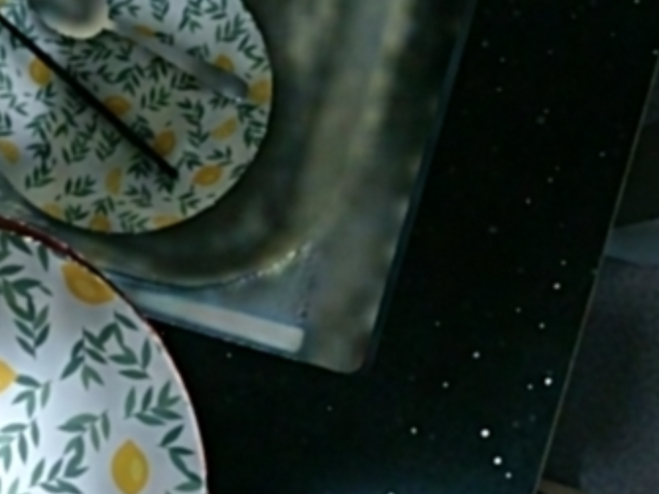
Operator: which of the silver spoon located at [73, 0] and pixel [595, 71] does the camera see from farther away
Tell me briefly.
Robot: That would be the silver spoon located at [73, 0].
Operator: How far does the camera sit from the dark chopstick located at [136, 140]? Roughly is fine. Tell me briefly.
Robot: It's roughly 49 cm from the lens.
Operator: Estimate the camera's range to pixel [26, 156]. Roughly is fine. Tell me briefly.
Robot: About 48 cm from the camera.
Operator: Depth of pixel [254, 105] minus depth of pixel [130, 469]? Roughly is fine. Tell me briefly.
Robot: Pixel [254, 105] is 25 cm farther back.
